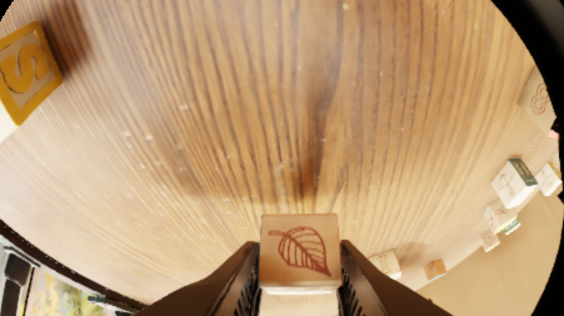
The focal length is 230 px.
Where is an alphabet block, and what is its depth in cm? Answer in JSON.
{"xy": [299, 269], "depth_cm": 7.7}
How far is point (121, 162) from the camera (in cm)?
8.8
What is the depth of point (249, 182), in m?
0.111
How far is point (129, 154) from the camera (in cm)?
8.6
